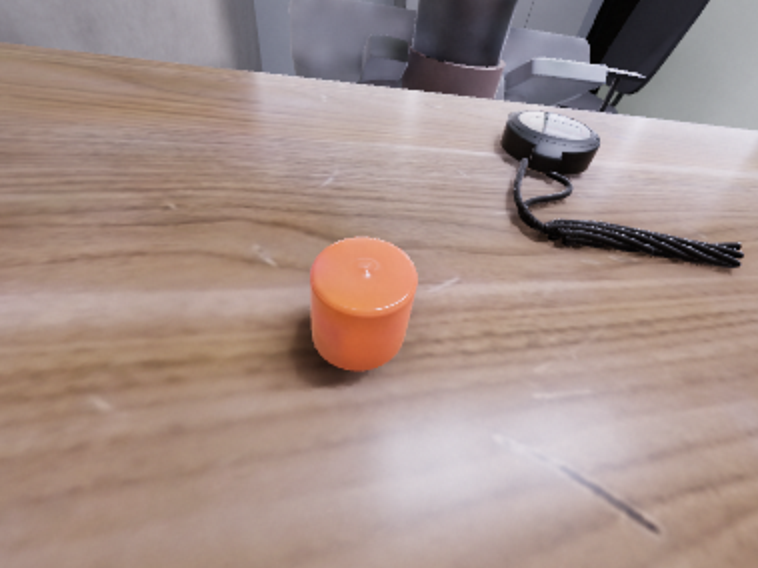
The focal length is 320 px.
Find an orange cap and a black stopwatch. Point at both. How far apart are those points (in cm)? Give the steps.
Orange cap: at (367, 323), depth ≈ 7.2 cm
Black stopwatch: at (523, 135), depth ≈ 19.1 cm
Difference in the image plane ≈ 11.1 cm
Depth difference = 19.1 - 7.2 = 11.9 cm
Straight-line distance = √(difference in the image plane² + depth difference²) = √(11.1² + 11.9²) = 16.3 cm
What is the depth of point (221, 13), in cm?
157.8
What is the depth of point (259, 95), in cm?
21.4
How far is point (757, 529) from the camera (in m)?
0.074
